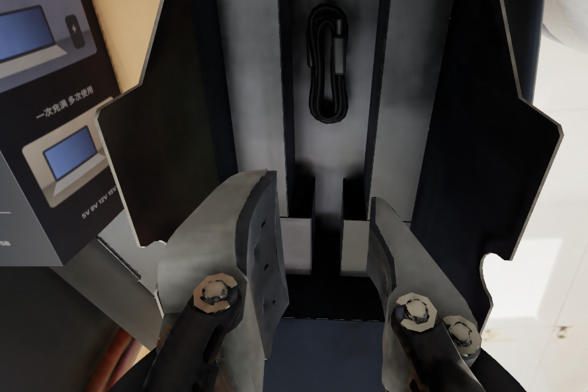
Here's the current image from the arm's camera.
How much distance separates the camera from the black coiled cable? 7.2 in
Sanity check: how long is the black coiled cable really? 2.4 in
